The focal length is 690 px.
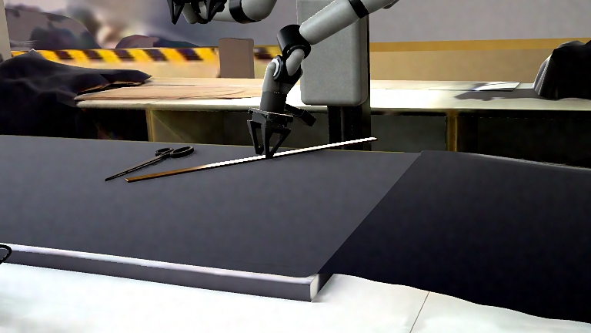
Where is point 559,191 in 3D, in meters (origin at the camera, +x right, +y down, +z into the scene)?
(0.494, 0.047, 1.290)

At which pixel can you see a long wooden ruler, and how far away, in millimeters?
[185,171], 1464 millimeters

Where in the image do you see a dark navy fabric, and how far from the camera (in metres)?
(505, 247), 1.012 metres

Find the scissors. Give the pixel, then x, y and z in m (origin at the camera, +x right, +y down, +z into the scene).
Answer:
[178, 153], at (-0.271, -0.029, 1.603)

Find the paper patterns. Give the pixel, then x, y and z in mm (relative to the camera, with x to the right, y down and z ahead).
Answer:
(191, 95), at (-412, -283, 2745)

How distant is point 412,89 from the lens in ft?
8.801

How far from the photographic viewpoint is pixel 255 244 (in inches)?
40.58

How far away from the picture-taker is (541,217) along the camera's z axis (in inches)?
45.10

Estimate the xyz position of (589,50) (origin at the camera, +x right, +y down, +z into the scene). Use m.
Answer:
(1.008, -0.396, 2.363)

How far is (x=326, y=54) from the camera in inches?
69.55

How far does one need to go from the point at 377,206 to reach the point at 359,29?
0.685 meters

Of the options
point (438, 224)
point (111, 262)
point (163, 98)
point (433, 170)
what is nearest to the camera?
point (111, 262)

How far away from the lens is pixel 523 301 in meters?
0.848

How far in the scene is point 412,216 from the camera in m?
1.126

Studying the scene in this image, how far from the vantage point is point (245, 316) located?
2.856 ft

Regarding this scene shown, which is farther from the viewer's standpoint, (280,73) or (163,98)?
(163,98)

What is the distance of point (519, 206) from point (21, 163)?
111.9cm

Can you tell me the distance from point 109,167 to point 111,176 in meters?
0.110

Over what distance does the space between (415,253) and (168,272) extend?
34.9cm

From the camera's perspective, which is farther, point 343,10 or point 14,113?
point 14,113

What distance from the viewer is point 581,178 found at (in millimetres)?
1377
